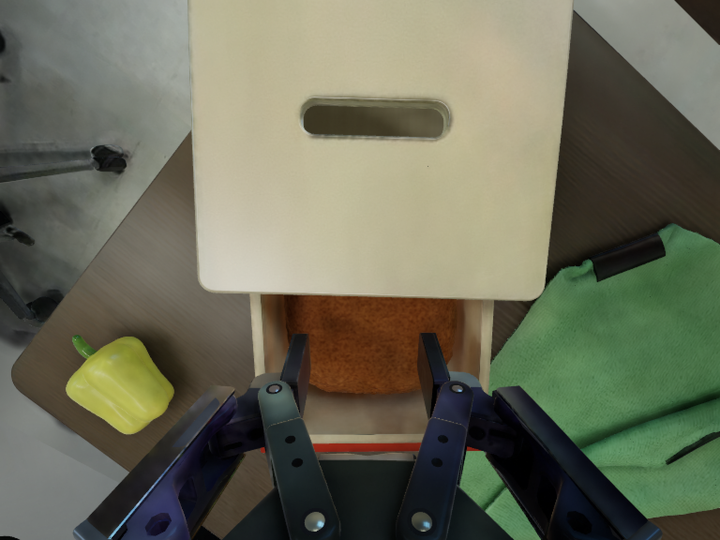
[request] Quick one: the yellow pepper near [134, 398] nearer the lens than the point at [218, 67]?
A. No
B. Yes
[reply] A
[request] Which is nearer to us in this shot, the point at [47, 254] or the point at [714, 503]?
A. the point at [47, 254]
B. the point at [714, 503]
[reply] B
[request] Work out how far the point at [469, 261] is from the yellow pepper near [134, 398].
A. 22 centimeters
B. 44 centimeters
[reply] A
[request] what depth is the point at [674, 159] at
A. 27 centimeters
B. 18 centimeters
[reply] A
